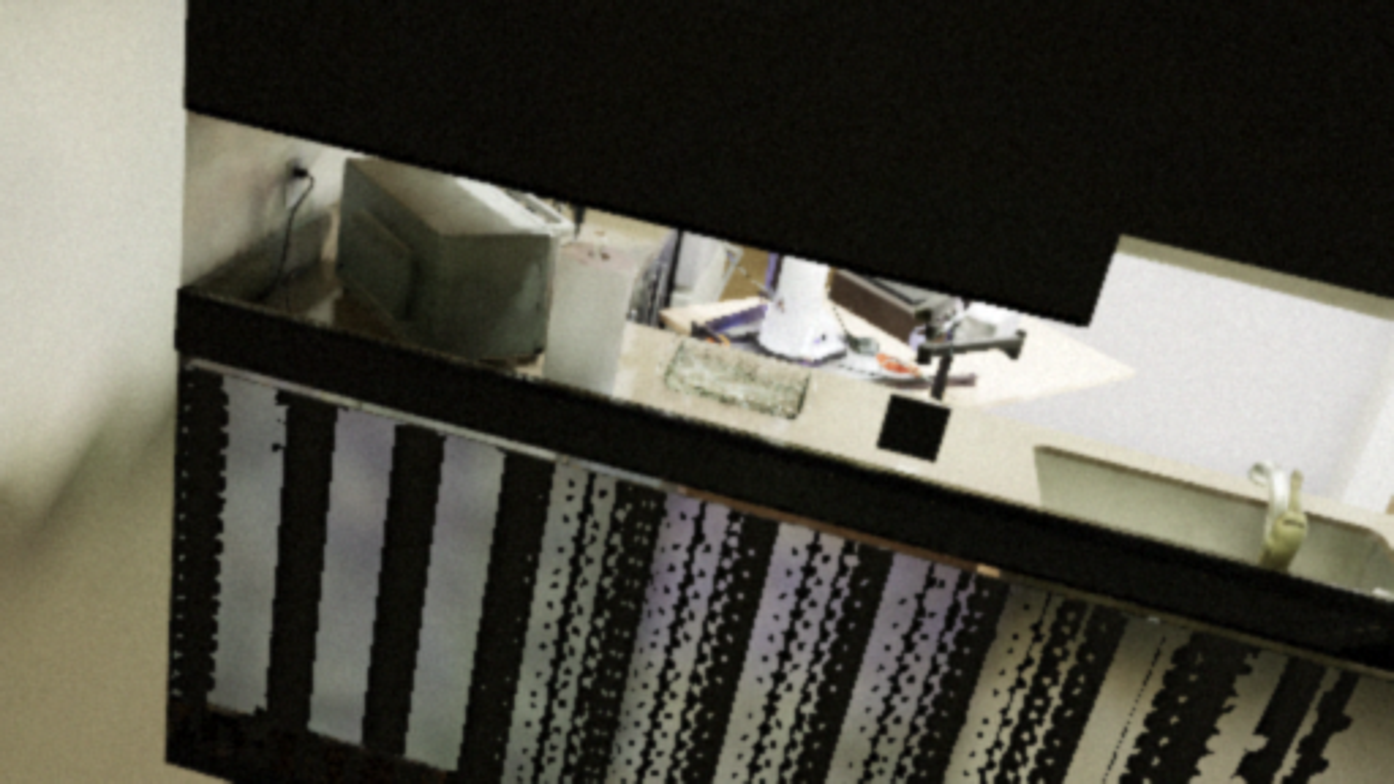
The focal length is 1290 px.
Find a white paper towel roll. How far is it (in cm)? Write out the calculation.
Pixel: (578, 347)
Edge pixels: (553, 310), (626, 323)
Span in the image = √((626 − 553)² + (323 − 310)²) = 74 px
True span ≈ 13.0 cm
Distance from the camera = focal length × true span / span in the image = 1290 × 13.0 / 74 = 226.6 cm
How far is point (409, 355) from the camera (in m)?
2.240
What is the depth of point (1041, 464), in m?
2.691
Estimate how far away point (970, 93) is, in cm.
190.5
